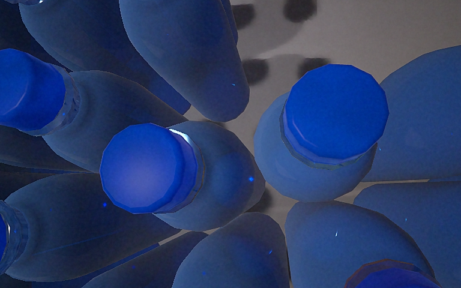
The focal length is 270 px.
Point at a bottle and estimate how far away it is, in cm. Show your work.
Position in the image: (210, 72)
Edges: (151, 67), (235, 41)
Apparent size = sqrt((235 - 151)^2 + (67 - 41)^2) = 88 px
Real size: about 5.6 cm
Depth = focal length * real size / apparent size = 270 * 5.6 / 88 = 17.2 cm
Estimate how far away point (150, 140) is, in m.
0.08
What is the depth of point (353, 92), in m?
0.07
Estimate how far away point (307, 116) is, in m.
0.07
